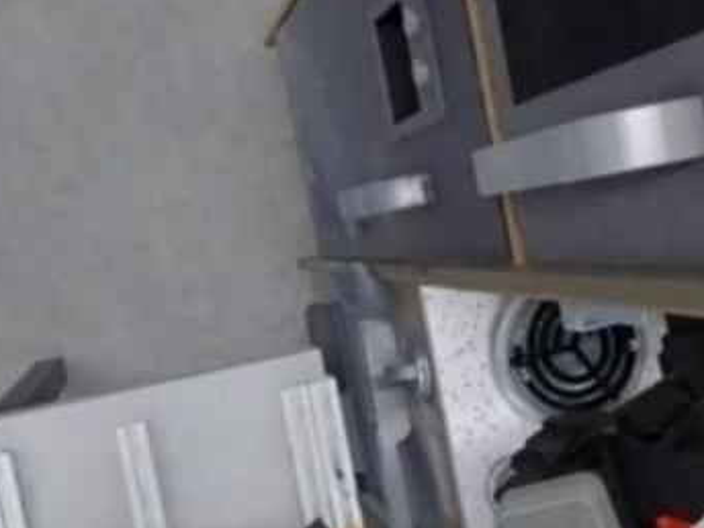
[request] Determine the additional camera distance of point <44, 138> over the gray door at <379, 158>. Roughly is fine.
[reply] 42 centimeters
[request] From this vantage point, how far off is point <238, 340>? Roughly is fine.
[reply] 131 centimeters
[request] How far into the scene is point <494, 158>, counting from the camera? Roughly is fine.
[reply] 46 centimeters
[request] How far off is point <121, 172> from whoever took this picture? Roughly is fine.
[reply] 127 centimeters
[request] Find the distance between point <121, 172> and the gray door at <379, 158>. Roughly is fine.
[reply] 55 centimeters
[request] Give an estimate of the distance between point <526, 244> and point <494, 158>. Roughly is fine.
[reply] 10 centimeters
